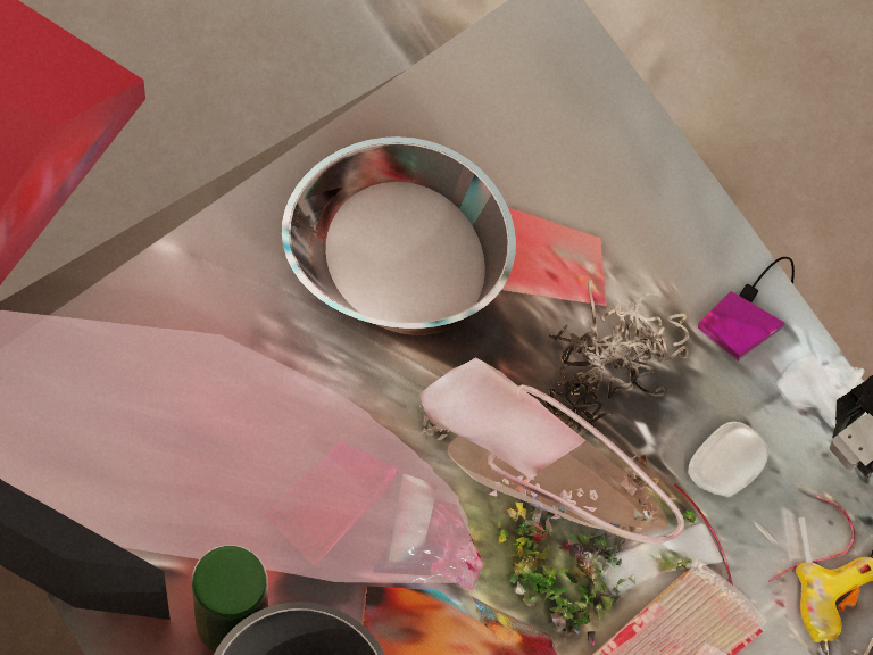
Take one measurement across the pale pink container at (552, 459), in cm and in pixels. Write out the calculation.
Actual size ≈ 13.7 cm
Edge pixels: (525, 501), (581, 417)
Apparent size = √((581 - 525)² + (501 - 417)²) = 101 px
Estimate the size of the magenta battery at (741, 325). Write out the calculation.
Actual size ≈ 8.2 cm
Edge pixels: (716, 304), (762, 343)
Apparent size = √((762 - 716)² + (343 - 304)²) = 60 px
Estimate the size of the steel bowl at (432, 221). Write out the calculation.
Actual size ≈ 31.5 cm
Edge pixels: (292, 193), (510, 271)
Apparent size = √((510 - 292)² + (271 - 193)²) = 232 px
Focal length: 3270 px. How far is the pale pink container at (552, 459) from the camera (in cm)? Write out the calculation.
Distance from the camera = focal length × actual size / apparent size = 3270 × 13.7 / 101 = 443.6 cm
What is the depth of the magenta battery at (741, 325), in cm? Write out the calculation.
Distance from the camera = focal length × actual size / apparent size = 3270 × 8.2 / 60 = 446.9 cm
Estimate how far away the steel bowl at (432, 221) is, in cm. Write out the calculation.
Distance from the camera = focal length × actual size / apparent size = 3270 × 31.5 / 232 = 444.0 cm
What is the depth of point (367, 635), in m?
4.102
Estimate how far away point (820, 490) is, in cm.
439.5
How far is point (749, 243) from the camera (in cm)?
452.1
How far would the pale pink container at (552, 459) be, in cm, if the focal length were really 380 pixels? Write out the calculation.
Distance from the camera = focal length × actual size / apparent size = 380 × 13.7 / 101 = 51.5 cm
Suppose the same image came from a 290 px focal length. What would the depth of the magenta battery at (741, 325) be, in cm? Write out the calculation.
Distance from the camera = focal length × actual size / apparent size = 290 × 8.2 / 60 = 39.6 cm
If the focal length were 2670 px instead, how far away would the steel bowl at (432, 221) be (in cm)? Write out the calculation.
Distance from the camera = focal length × actual size / apparent size = 2670 × 31.5 / 232 = 362.5 cm
